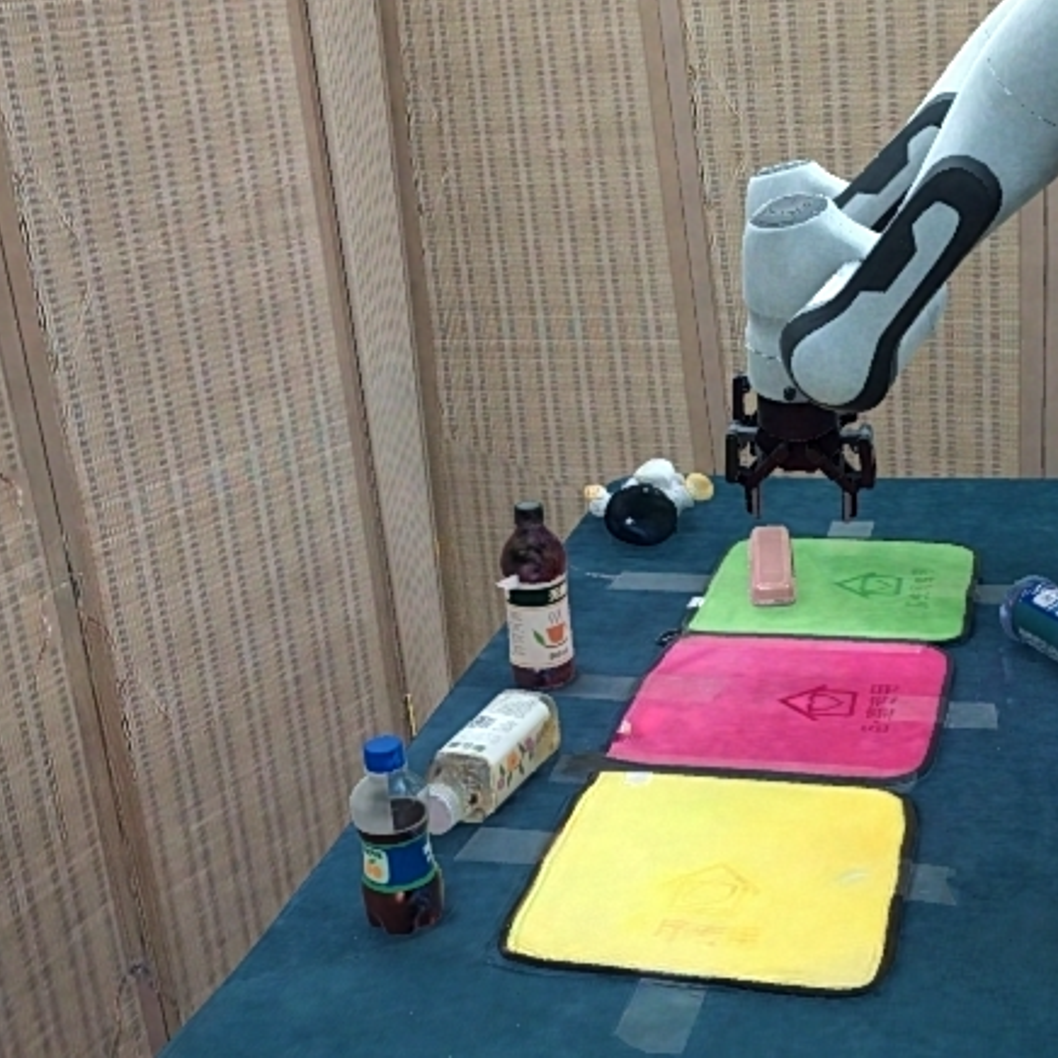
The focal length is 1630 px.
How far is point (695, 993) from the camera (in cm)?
116.6
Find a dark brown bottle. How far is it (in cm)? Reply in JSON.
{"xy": [539, 629], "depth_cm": 163.3}
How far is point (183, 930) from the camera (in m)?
2.067
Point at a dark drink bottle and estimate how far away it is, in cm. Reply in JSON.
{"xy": [401, 821], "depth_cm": 122.6}
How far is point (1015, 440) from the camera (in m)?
2.455
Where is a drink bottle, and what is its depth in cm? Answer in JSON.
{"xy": [486, 753], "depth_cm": 141.5}
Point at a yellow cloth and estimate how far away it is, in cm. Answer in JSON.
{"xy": [840, 848], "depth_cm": 132.6}
